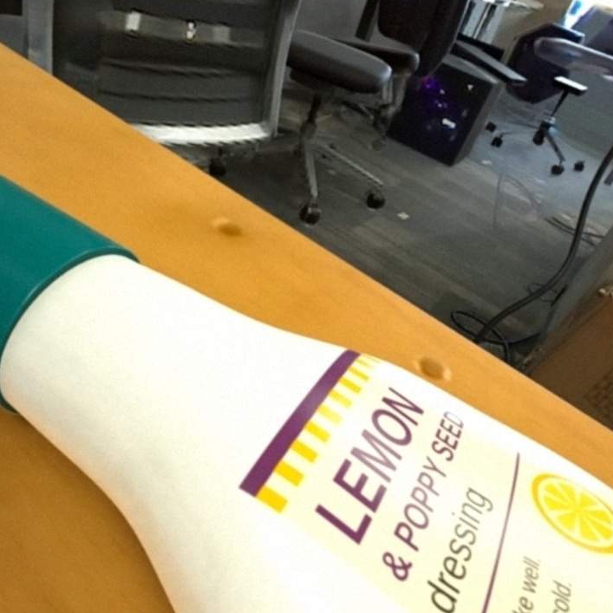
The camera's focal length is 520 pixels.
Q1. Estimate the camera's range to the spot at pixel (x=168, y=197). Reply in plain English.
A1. I'd estimate 0.182m.

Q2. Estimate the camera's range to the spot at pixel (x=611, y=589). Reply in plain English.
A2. I'd estimate 0.067m.

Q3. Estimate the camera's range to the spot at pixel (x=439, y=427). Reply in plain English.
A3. I'd estimate 0.081m.

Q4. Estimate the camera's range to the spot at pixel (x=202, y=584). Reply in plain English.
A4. I'd estimate 0.062m.

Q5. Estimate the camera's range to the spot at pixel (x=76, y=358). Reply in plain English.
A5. I'd estimate 0.075m.

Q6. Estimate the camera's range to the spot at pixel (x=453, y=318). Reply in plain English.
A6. I'd estimate 1.606m.

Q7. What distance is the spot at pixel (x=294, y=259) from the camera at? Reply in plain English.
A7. The spot at pixel (x=294, y=259) sits about 0.175m away.

